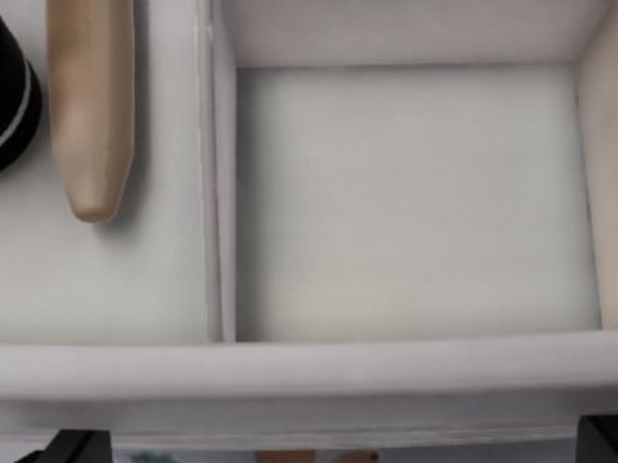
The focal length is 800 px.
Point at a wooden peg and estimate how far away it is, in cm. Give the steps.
Pixel: (100, 170)
Endpoints: (49, 111), (134, 111)
Size in pixels = 134 − 49 = 85 px
Actual size ≈ 1.3 cm
Depth = focal length × actual size ÷ size in pixels = 800 × 1.3 ÷ 85 = 12.2 cm
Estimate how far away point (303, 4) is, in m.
0.116
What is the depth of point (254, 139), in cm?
13.3
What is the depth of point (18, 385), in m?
0.100
